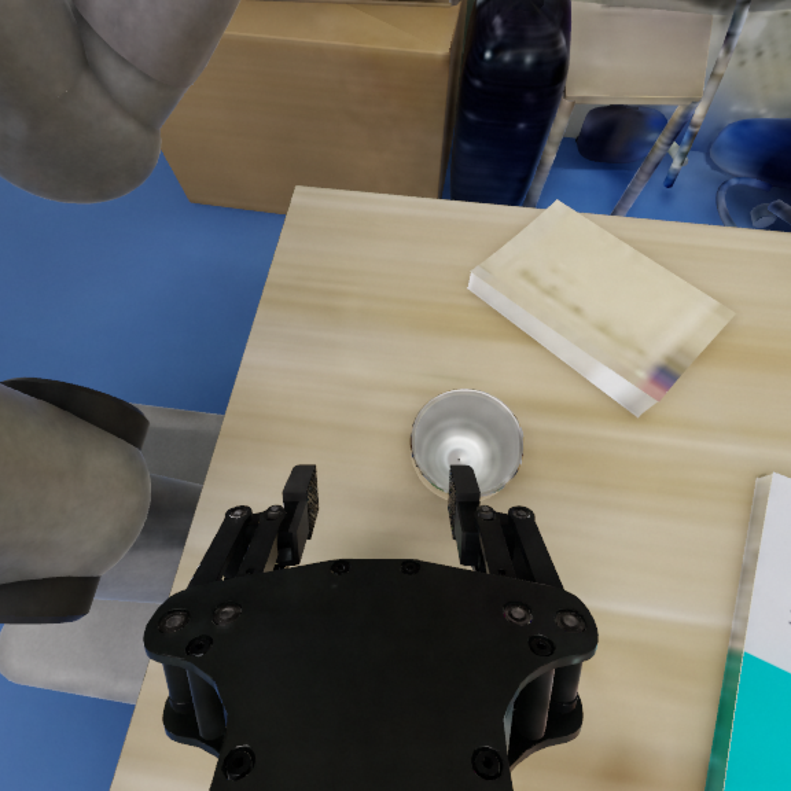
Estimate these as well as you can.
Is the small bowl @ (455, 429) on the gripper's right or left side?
Right.

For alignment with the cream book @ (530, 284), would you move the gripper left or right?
Right.

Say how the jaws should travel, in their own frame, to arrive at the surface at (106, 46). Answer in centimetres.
18.2 cm to the left / 19.5 cm up / 21.8 cm forward.

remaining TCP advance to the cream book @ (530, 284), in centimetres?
Around 28.4 cm.

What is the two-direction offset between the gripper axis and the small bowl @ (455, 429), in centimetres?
5.2 cm to the right / 6.7 cm down.

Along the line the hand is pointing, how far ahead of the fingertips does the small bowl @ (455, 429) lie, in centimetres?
Around 20.2 cm.

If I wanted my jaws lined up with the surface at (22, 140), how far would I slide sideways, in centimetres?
24.6 cm to the left.

